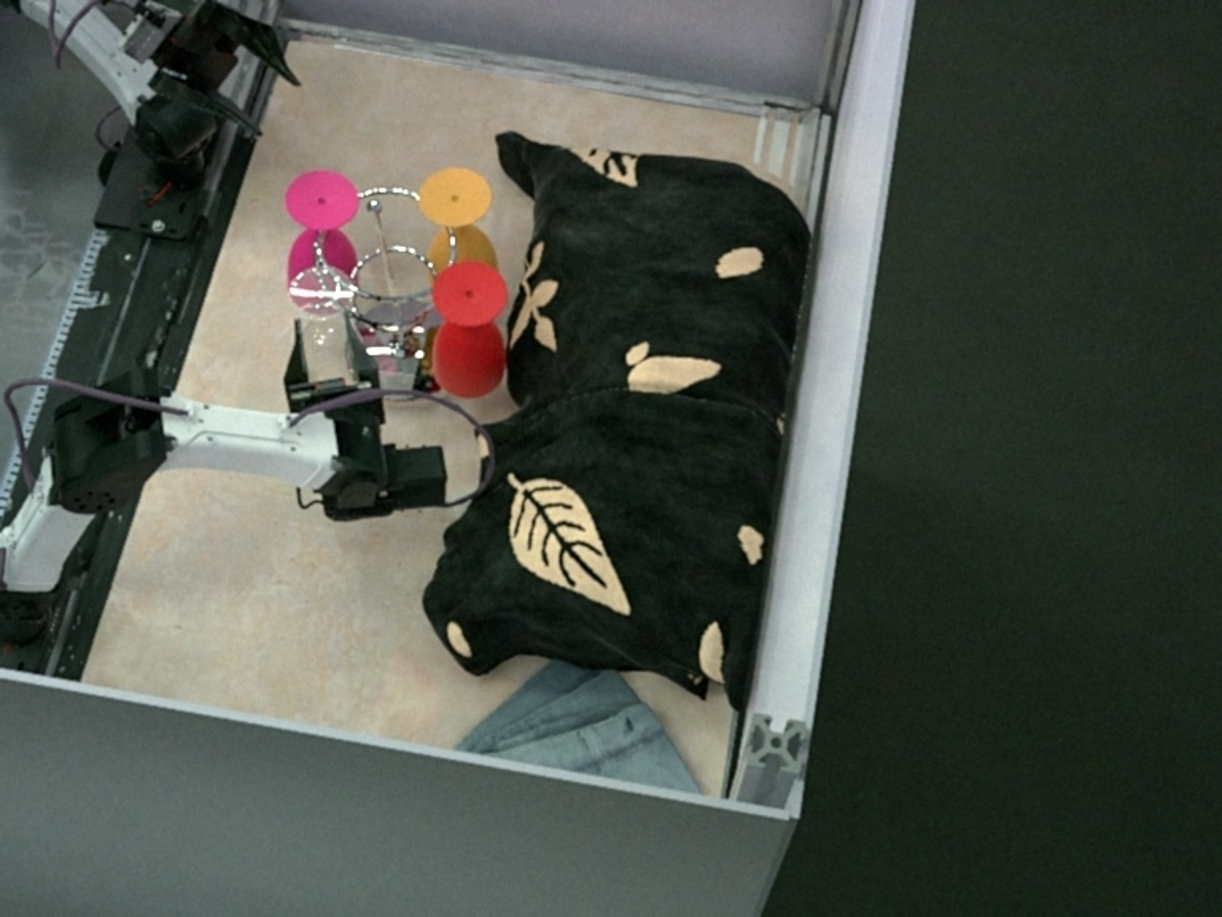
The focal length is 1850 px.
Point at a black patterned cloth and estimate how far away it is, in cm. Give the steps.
Location: (642, 357)
Edges: (582, 668), (653, 154)
Size in pixels = √((653 - 582)² + (668 - 154)²) = 519 px
Actual size ≈ 58.9 cm
Depth = focal length × actual size / size in pixels = 1850 × 58.9 / 519 = 210.0 cm
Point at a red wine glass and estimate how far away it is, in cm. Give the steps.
Location: (479, 360)
Edges: (437, 330), (499, 330)
Size in pixels = 499 - 437 = 62 px
Actual size ≈ 6.7 cm
Depth = focal length × actual size / size in pixels = 1850 × 6.7 / 62 = 199.9 cm
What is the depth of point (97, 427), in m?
1.70
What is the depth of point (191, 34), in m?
1.89
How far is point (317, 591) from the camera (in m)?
2.05
